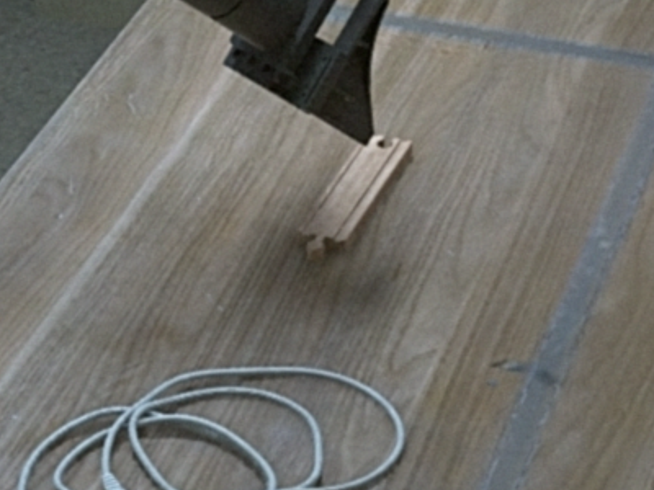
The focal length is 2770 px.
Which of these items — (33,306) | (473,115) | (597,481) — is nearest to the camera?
(597,481)

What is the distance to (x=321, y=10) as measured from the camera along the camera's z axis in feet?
6.46

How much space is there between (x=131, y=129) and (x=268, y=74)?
26.0 centimetres

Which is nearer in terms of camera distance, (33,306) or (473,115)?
(33,306)

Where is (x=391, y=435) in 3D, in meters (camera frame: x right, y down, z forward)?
(0.044, 0.129, 1.885)

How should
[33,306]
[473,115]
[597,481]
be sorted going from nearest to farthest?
[597,481], [33,306], [473,115]

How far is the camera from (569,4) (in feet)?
7.81

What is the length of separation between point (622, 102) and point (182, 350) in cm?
47.8

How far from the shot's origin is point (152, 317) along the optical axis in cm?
200.3

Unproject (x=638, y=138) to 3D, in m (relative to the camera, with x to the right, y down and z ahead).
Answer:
(0.247, -0.085, 2.197)

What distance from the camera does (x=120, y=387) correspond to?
193.4 centimetres

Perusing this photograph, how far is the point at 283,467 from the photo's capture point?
1.86 meters

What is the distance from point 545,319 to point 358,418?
17.7cm

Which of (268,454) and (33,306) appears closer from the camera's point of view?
(268,454)

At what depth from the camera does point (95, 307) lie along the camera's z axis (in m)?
2.01

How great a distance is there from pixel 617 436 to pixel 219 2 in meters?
0.41

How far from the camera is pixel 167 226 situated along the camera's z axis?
2.10m

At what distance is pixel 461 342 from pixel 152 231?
271mm

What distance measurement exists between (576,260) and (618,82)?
0.865 ft

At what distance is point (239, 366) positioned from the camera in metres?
1.95

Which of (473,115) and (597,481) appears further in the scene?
(473,115)

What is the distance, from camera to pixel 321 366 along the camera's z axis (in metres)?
1.95

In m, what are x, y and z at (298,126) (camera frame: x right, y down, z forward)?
(-0.023, -0.095, 2.219)
